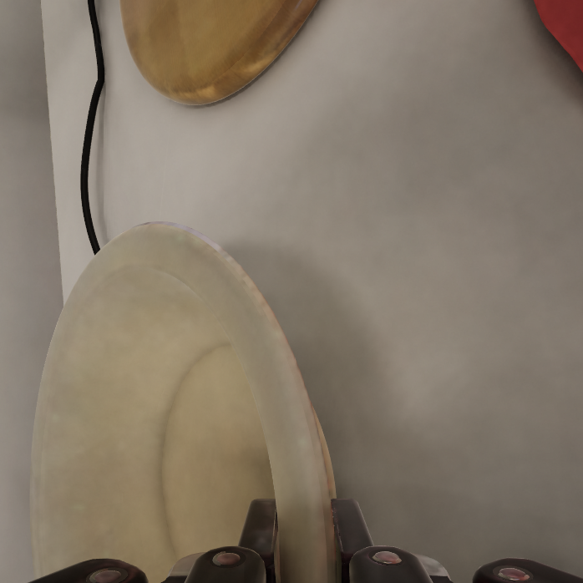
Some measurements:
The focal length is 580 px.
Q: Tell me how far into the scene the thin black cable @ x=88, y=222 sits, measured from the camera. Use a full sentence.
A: The camera is separated from the thin black cable @ x=88, y=222 by 11.7 inches.
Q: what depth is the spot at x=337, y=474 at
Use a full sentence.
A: The photo places the spot at x=337, y=474 at a depth of 6.9 inches.
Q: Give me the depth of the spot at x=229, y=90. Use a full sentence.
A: In camera coordinates, the spot at x=229, y=90 has a depth of 8.6 inches.
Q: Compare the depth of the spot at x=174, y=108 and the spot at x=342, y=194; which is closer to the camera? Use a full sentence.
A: When the spot at x=174, y=108 and the spot at x=342, y=194 are compared by distance to the camera, the closer is the spot at x=342, y=194.
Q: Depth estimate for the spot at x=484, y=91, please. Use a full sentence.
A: Along the camera's viewing axis, the spot at x=484, y=91 is 5.7 inches out.
